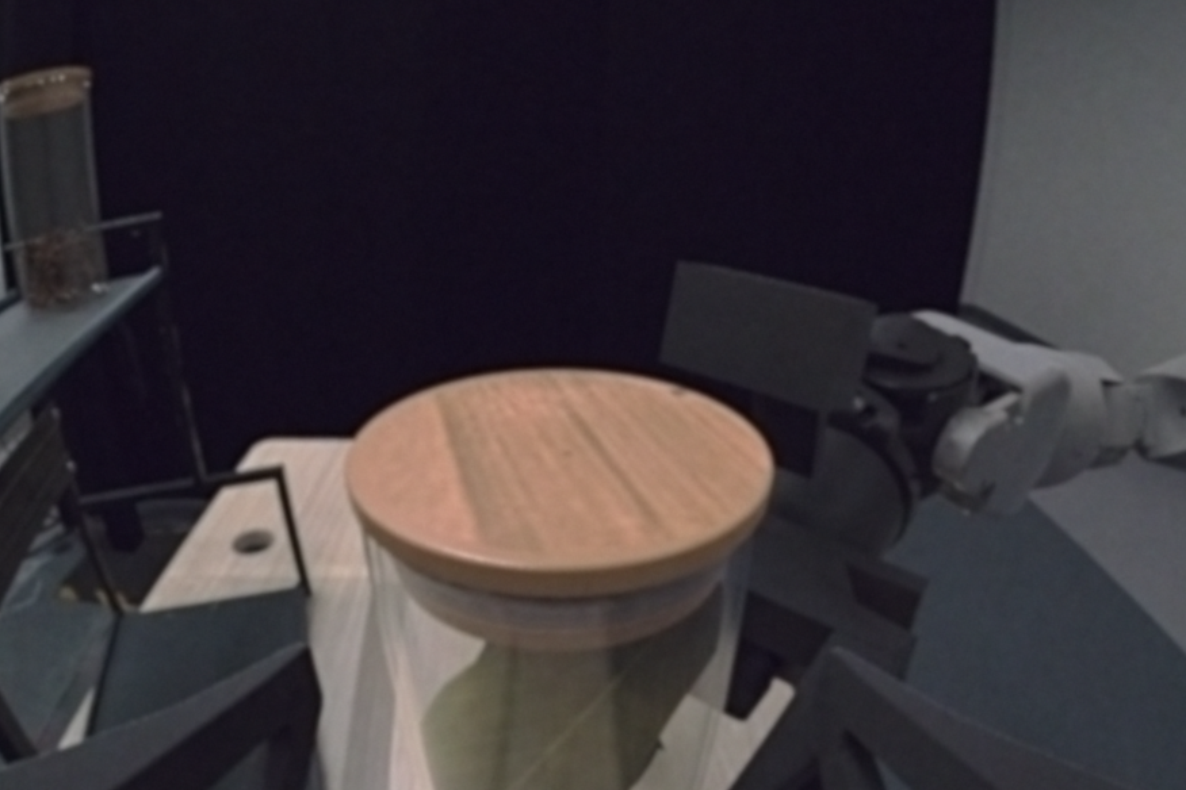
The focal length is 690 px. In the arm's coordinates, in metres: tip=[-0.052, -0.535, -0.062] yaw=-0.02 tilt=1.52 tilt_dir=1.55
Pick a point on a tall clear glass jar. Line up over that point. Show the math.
Tall clear glass jar: pixel (57, 217)
Where the gripper would land: (563, 772)
Error right in the image ≈ -0.332 m
Error up in the image ≈ 0.265 m
Image right, in the arm's axes = (cos(yaw), sin(yaw)) = (cos(-0.02), sin(-0.02)) = (1.000, -0.020)
Image up, in the arm's axes = (-sin(yaw), cos(yaw)) = (0.020, 1.000)
Move = error right × image right + error up × image up = -0.332 × (1.000, -0.020) + 0.265 × (0.020, 1.000) = (-0.327, 0.272) m
New position = tip + move = (-0.052, -0.535) + (-0.327, 0.272) = (-0.379, -0.263) m
Length of the move = √((-0.327)² + 0.272²) = 0.425 m
Lined up already (within 0.02 m)? 0.425 ≥ 0.02, so no
